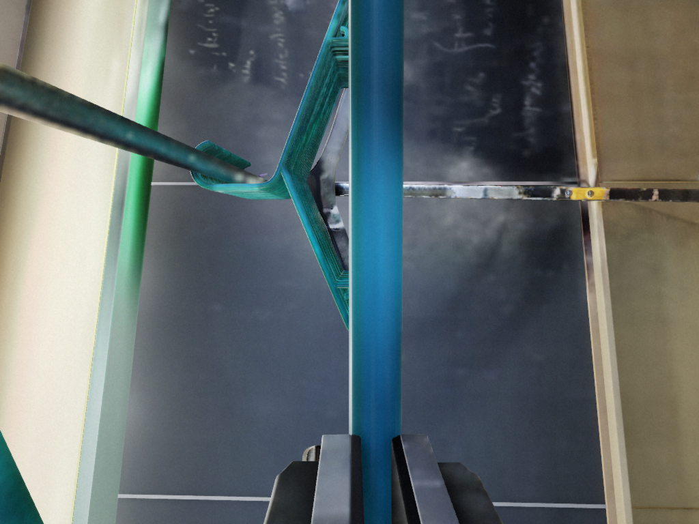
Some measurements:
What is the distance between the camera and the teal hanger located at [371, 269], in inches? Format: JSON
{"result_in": 4}
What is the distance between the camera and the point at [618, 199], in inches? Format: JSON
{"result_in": 42}
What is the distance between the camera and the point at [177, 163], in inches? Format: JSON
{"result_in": 23}
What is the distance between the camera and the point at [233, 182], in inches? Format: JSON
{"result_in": 33}
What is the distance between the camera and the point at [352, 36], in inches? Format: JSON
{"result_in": 4}
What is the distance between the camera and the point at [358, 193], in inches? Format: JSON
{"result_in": 4}
